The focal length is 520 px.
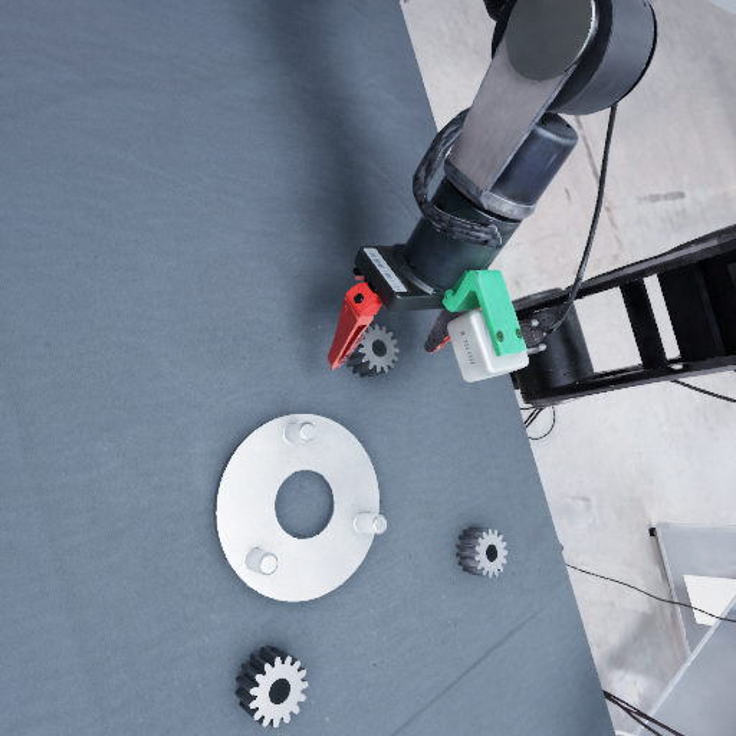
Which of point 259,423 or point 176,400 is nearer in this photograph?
point 176,400

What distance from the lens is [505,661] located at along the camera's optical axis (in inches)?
19.21

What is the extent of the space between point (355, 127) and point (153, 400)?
0.325 meters

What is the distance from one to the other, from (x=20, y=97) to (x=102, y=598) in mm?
325

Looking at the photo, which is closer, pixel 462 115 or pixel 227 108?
pixel 462 115

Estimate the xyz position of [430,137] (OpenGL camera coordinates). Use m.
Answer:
(0.068, 0.250, -0.561)

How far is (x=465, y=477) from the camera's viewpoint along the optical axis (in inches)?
19.71

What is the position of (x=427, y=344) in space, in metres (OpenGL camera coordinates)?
(0.052, 0.021, -0.453)

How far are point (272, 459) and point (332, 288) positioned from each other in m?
0.159

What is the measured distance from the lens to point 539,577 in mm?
535

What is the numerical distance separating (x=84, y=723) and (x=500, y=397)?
1.418 feet

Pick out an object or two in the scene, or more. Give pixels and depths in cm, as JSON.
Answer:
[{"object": "planetary gear", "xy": [260, 677], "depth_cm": 33.4}, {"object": "silver carrier plate", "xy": [342, 535], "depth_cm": 40.6}]

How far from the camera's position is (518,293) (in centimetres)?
205.1

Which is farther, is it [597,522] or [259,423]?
[597,522]

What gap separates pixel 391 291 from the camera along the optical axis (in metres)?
0.322

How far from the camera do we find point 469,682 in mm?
460

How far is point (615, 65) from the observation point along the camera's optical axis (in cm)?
24.4

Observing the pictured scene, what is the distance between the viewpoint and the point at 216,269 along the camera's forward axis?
0.394m
